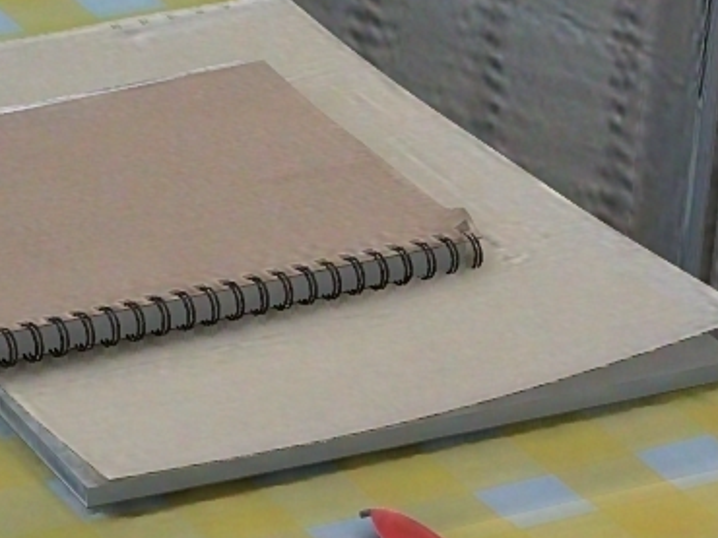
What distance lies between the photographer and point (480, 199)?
1.488 metres

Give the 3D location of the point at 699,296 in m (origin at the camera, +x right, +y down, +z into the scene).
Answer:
(0.105, 0.008, 1.412)

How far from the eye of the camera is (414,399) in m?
1.360

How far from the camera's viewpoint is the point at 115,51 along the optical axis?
158.3 cm

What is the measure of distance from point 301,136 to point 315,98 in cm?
5.7

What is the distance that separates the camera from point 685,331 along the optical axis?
54.76 inches

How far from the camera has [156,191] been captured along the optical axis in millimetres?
1461

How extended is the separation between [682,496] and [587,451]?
3.7 centimetres

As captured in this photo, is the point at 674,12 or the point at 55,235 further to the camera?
the point at 674,12

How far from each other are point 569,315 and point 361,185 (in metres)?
0.100

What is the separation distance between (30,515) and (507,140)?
672 millimetres

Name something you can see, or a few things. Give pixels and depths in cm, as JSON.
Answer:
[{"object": "small brown spiral notebook", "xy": [37, 199], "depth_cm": 145.1}]

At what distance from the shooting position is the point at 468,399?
136.0 centimetres

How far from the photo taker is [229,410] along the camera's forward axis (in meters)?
1.350

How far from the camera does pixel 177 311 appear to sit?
1393 mm

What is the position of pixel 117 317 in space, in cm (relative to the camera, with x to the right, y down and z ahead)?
(-7.2, 1.5, 137.5)

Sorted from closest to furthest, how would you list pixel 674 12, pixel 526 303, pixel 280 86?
1. pixel 526 303
2. pixel 280 86
3. pixel 674 12
